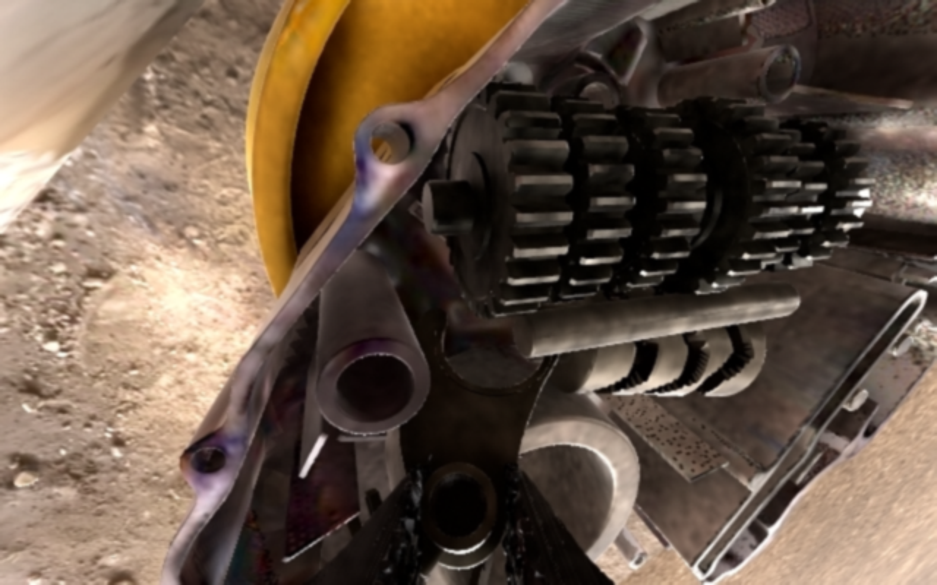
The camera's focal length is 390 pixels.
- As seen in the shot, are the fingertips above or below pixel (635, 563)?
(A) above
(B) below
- A
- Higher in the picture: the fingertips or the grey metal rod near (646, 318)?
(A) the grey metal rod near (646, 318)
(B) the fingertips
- A
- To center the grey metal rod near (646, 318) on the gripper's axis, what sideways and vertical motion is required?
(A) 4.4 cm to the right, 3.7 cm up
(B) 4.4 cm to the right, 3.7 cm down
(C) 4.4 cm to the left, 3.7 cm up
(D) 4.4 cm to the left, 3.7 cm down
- A
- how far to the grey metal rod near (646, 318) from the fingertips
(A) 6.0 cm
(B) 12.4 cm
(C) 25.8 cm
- A
